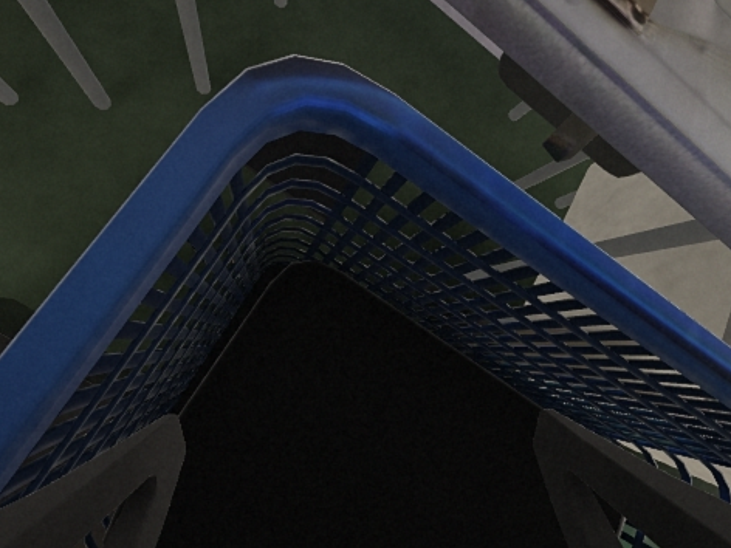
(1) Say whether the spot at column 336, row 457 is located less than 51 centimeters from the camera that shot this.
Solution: Yes
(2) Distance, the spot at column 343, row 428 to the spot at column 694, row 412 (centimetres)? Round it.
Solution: 30
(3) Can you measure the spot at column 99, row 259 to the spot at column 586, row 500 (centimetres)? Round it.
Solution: 18
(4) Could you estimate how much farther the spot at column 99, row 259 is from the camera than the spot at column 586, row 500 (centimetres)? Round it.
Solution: 6
